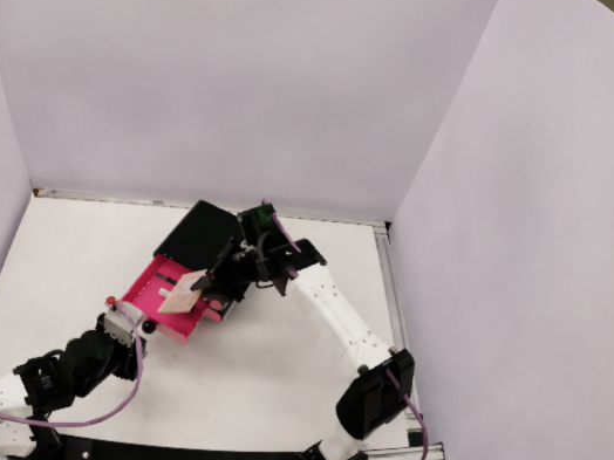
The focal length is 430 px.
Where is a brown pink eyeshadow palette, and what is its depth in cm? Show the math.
Pixel: (179, 293)
Edges: (171, 313), (202, 270)
Apparent size = sqrt((202 - 171)**2 + (313 - 270)**2) = 53 px
Physical size ~ 10.9 cm
Depth = focal length * physical size / apparent size = 430 * 10.9 / 53 = 88.4 cm
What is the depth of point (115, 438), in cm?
82.1
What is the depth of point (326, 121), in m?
1.082
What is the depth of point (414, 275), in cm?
121.2
